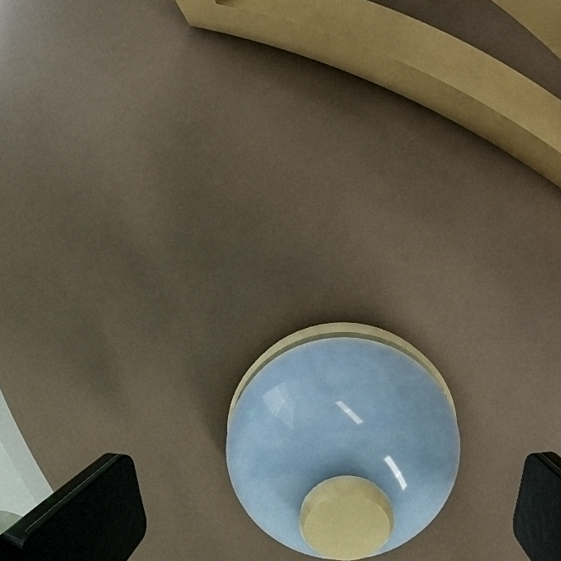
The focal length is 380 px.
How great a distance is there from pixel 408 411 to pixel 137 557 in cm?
13.1

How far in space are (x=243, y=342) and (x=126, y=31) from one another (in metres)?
0.128

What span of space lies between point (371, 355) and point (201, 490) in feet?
0.263

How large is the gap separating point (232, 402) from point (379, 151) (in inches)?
3.32

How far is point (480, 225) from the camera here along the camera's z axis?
10.0cm

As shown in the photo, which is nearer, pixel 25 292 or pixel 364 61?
pixel 364 61

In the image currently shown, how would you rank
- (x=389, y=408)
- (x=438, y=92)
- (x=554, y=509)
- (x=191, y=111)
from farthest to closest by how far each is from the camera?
(x=191, y=111) → (x=438, y=92) → (x=389, y=408) → (x=554, y=509)

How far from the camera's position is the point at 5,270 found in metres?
0.125

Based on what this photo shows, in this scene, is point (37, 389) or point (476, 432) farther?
point (37, 389)

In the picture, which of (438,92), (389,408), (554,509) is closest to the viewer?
(554,509)

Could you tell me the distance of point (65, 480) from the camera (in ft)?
0.401

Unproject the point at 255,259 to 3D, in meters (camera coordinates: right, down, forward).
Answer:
(-0.007, -0.006, 0.110)

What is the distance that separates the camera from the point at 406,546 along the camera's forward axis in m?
0.103

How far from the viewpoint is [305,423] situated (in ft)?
0.236

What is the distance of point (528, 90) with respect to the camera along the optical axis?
81 mm

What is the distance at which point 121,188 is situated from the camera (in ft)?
0.384

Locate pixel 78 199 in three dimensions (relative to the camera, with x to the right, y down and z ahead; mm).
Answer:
(-72, -30, 120)

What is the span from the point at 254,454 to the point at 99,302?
3.01 inches

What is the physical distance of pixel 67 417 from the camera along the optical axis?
0.121 meters

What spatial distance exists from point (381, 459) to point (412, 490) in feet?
0.037

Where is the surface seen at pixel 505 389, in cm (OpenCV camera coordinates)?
(7.0, 3.3, 9.9)

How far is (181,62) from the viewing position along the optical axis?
0.115m
